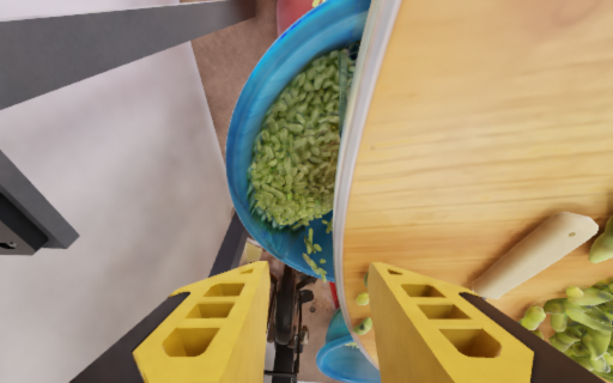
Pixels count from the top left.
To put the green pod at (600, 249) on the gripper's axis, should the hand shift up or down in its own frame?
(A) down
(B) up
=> A
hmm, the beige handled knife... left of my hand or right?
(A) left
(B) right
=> B
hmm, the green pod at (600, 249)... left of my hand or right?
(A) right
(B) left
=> A
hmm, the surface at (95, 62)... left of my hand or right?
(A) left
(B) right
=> A
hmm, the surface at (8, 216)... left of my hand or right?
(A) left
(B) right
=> A
